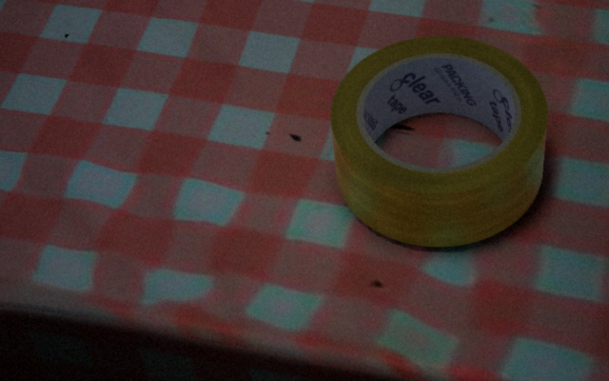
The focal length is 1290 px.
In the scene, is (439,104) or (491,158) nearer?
(491,158)

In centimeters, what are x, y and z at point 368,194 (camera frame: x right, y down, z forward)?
(3.2, 0.2, 64.4)

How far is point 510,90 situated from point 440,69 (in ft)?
0.145

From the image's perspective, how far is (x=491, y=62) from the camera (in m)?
0.675

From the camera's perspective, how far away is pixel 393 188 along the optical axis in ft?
2.056

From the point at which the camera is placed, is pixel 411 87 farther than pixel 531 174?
Yes

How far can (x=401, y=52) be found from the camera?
68.4cm

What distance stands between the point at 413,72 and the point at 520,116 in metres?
0.068

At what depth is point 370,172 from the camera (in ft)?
2.076

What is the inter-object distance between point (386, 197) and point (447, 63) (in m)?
0.092

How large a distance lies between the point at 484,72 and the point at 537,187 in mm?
66

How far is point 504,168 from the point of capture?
0.628 m

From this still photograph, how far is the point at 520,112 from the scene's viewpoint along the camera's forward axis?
0.650 m

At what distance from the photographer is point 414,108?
707mm

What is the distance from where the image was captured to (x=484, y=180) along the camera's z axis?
24.55 inches

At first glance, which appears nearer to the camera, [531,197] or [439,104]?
[531,197]

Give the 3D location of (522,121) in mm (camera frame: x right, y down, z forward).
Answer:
(109, -34, 646)

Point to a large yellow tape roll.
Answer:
(445, 200)
